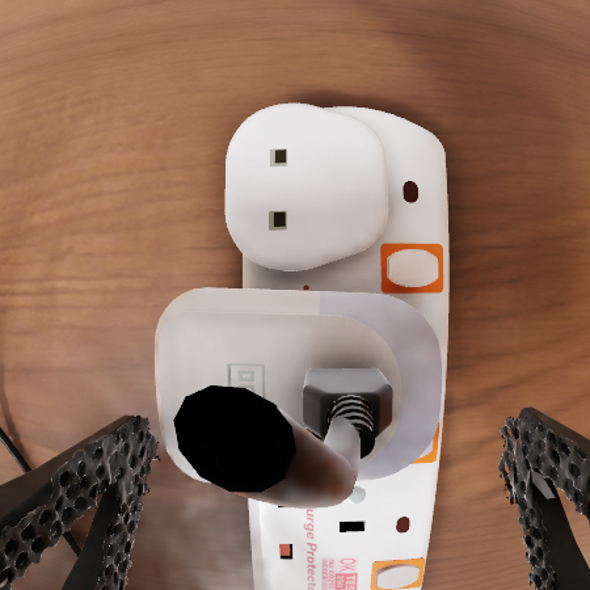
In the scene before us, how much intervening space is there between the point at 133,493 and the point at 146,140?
0.126 meters

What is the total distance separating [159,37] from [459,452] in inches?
8.32

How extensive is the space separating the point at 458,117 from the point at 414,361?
105 millimetres

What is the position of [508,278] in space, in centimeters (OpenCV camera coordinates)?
(8.0, -0.6, 13.9)

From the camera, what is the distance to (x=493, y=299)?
0.459 ft

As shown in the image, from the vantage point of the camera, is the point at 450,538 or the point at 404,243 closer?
the point at 404,243

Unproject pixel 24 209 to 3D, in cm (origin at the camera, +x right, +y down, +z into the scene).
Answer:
(-12.0, -3.8, 15.2)

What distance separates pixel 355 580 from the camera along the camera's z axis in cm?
12.1

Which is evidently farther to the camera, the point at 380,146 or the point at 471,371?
the point at 471,371

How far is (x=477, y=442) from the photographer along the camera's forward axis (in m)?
0.141

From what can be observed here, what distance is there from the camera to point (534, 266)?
138 millimetres

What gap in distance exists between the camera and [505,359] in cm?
14.0

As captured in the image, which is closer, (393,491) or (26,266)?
(393,491)

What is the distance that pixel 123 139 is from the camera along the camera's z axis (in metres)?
0.148

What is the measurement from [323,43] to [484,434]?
0.545 feet

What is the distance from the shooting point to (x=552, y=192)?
0.449 ft

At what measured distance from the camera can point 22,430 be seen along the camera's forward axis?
0.508 feet
